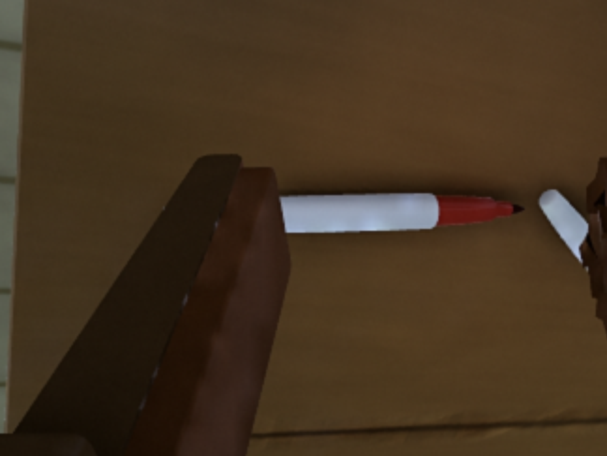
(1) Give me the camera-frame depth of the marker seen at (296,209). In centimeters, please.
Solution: about 22 cm
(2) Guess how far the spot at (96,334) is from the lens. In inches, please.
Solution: about 2 in
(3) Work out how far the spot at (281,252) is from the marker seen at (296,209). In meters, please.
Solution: about 0.15 m
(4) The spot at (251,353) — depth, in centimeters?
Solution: about 6 cm
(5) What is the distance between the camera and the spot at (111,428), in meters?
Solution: about 0.04 m
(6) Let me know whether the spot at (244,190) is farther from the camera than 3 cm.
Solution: yes
